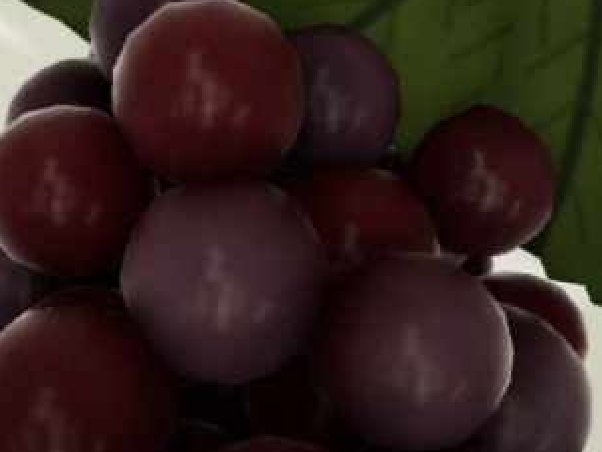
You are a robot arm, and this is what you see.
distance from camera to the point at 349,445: 11 cm
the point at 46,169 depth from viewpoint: 9 cm
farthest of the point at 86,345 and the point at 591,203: the point at 591,203
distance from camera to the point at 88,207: 9 cm
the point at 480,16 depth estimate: 11 cm
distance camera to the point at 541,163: 10 cm
